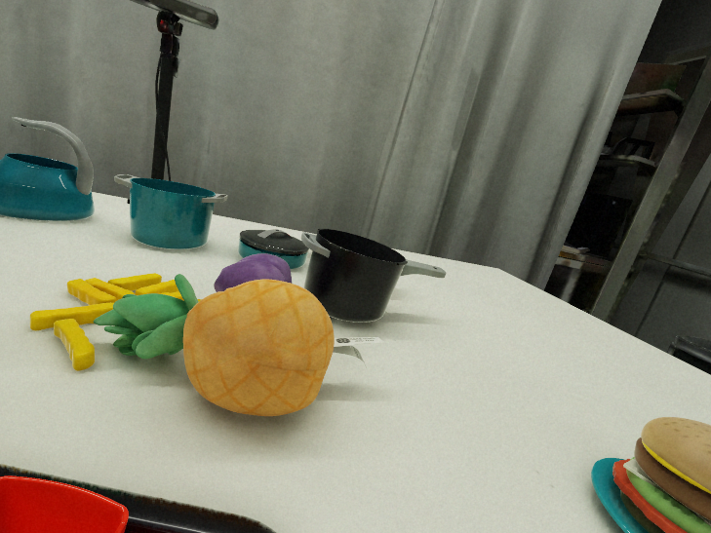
Okay, the toy hamburger at x=708, y=464 versus the teal pot at x=190, y=208: which one's closer to the camera?
=> Between the toy hamburger at x=708, y=464 and the teal pot at x=190, y=208, the one that comes first in depth is the toy hamburger.
Compute the depth of the black saucepan at x=355, y=261 in camera coordinates.
=> Looking through the camera, the black saucepan at x=355, y=261 is about 35.2 cm away.
Tell me which of the yellow fry at x=83, y=351 and point x=643, y=386 is more distant from the lens.
=> Seen from the camera, of the yellow fry at x=83, y=351 and point x=643, y=386 the further one is point x=643, y=386.
Determine the additional camera distance of point x=381, y=207 over point x=402, y=286.
=> Compared with point x=402, y=286, point x=381, y=207 is farther from the lens by 44.2 cm.
